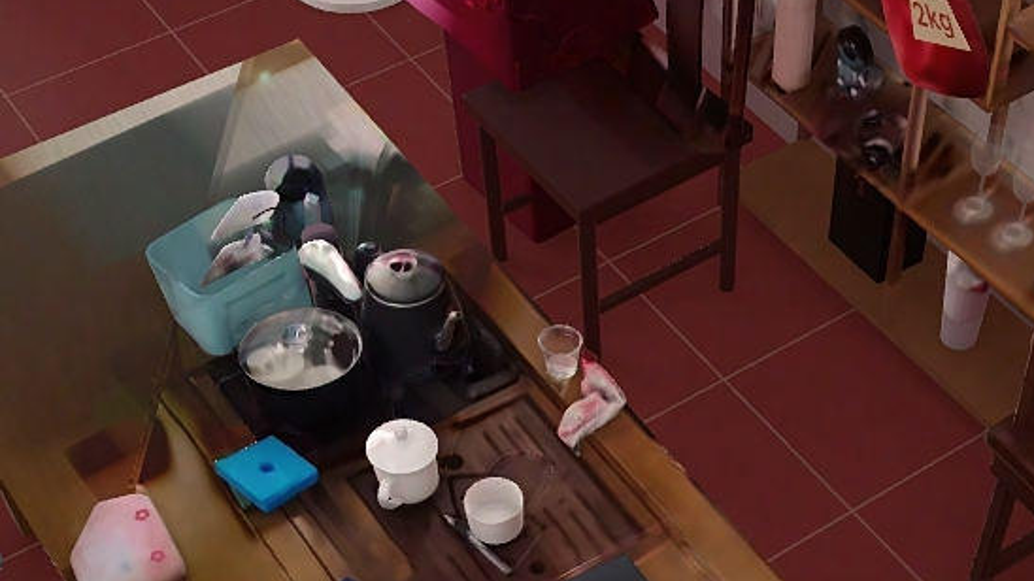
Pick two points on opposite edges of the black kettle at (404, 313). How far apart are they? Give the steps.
Actual span: about 14.1 cm
Edge pixels: (360, 317), (462, 309)
Span in the image = sqrt((462 - 360)^2 + (317 - 309)^2) = 102 px
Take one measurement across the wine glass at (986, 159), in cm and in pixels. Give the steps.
Actual span: about 17.6 cm
Edge pixels: (977, 218), (992, 124)
Span in the image = sqrt((992 - 977)^2 + (218 - 124)^2) = 95 px
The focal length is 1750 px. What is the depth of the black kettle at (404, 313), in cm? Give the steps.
Depth = focal length * actual span / span in the image = 1750 * 14.1 / 102 = 241.9 cm
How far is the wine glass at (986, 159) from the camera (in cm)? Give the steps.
Depth = focal length * actual span / span in the image = 1750 * 17.6 / 95 = 324.2 cm
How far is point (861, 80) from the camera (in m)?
3.256
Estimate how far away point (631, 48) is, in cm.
339.0
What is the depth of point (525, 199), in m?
3.543
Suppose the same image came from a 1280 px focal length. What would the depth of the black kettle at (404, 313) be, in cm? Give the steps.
Depth = focal length * actual span / span in the image = 1280 * 14.1 / 102 = 176.9 cm
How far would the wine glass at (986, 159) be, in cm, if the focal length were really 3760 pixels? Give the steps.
Depth = focal length * actual span / span in the image = 3760 * 17.6 / 95 = 696.6 cm
